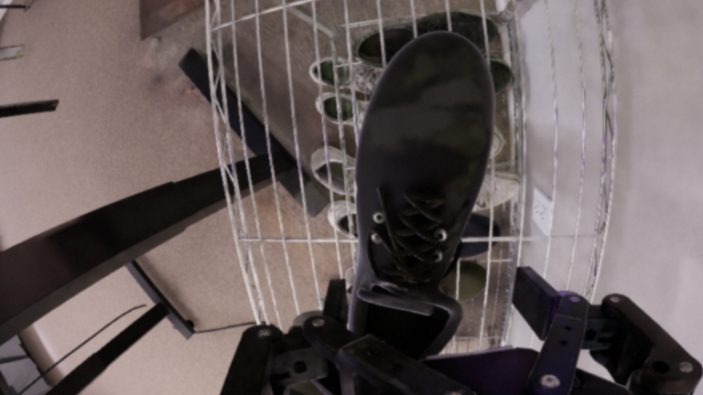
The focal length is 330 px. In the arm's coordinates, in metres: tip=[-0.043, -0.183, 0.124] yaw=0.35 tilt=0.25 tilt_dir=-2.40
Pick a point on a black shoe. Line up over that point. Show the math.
Black shoe: at (430, 213)
Spot straight below the gripper: (431, 250)
Error right in the image ~ -0.002 m
Error up in the image ~ 0.025 m
Image right, in the arm's axes = (cos(yaw), sin(yaw)) = (cos(0.35), sin(0.35)) = (0.939, 0.343)
Image up, in the arm's axes = (-sin(yaw), cos(yaw)) = (-0.343, 0.939)
Move = error right * image right + error up * image up = -0.002 * (0.939, 0.343) + 0.025 * (-0.343, 0.939) = (-0.010, 0.023) m
Goal = tip + move = (-0.043, -0.183) + (-0.010, 0.023) = (-0.053, -0.160) m
Length of the move = sqrt((-0.010)**2 + 0.023**2) = 0.025 m
Lined up to begin with (within 0.02 m)? 0.025 >= 0.02, so no
